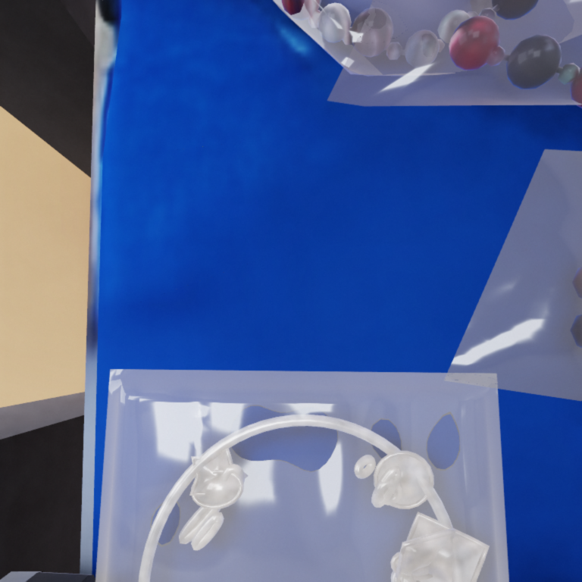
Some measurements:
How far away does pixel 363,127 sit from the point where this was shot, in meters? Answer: Close to 0.091 m.
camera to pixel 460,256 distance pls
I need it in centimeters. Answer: The depth is 8.6 cm.
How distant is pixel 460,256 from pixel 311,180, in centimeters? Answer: approx 3.5 cm
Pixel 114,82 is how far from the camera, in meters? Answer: I'd estimate 0.094 m.
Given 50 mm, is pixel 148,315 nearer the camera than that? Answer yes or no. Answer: no
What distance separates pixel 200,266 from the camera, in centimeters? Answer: Looks like 8.8 cm.
